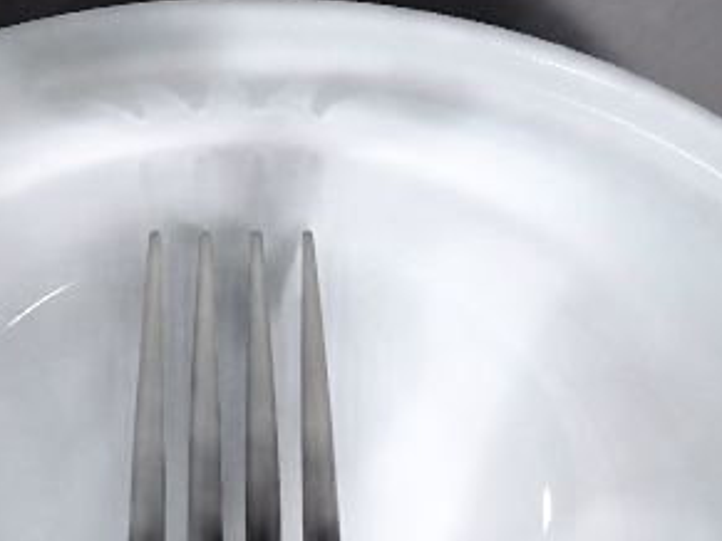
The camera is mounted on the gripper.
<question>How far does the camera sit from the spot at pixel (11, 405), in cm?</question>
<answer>15.0 centimetres</answer>
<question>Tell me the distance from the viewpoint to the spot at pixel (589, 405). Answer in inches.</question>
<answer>6.0 inches</answer>
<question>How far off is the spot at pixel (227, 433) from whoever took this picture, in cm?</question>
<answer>15.4 centimetres</answer>
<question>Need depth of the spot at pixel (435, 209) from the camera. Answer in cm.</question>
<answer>13.7 centimetres</answer>
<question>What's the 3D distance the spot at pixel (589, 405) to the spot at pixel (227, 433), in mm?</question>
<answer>47 millimetres</answer>
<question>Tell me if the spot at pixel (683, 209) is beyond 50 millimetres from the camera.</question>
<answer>Yes</answer>
